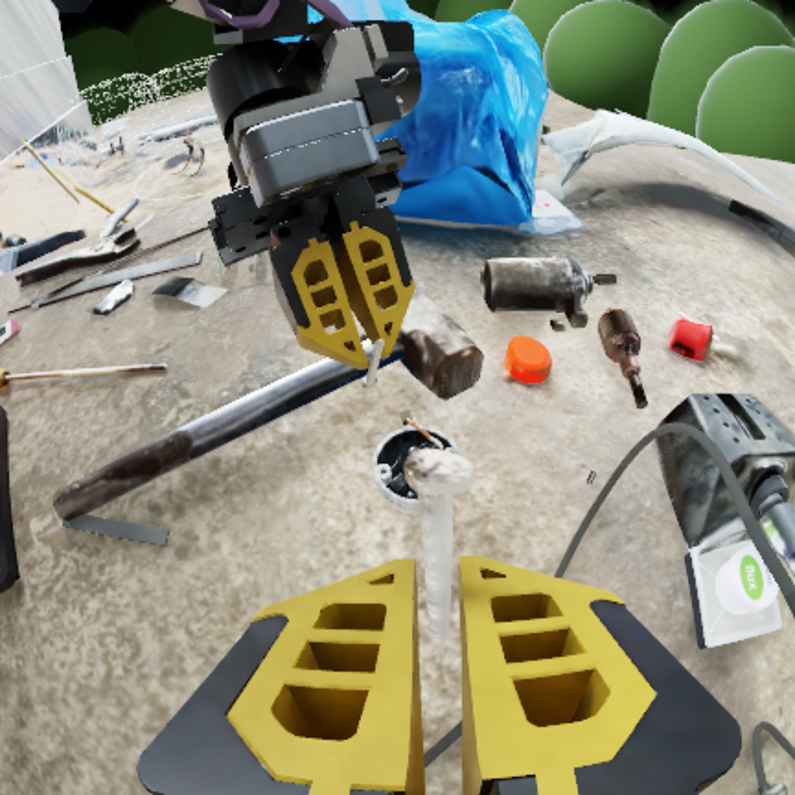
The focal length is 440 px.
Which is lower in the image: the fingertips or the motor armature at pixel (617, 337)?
The fingertips.
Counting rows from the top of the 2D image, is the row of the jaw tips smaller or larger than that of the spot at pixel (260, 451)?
Larger.
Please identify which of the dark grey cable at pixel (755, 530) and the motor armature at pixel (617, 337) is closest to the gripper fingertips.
The dark grey cable.
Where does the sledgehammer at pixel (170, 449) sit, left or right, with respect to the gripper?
Left.
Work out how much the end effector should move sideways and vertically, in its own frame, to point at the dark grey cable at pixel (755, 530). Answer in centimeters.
Right: 12.0 centimeters and down: 2.4 centimeters.
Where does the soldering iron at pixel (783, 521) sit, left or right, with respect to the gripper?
Right.
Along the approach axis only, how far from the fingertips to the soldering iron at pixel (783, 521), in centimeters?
About 6.9 centimeters.
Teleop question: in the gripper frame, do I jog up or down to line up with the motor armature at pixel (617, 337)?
Down.
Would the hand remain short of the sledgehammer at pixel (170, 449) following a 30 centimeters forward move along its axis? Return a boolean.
False
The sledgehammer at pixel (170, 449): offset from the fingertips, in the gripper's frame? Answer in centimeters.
Left: 17.4 centimeters, down: 6.8 centimeters and forward: 15.6 centimeters.
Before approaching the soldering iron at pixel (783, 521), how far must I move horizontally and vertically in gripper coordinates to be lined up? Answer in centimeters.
Right: 20.3 centimeters and down: 6.8 centimeters.
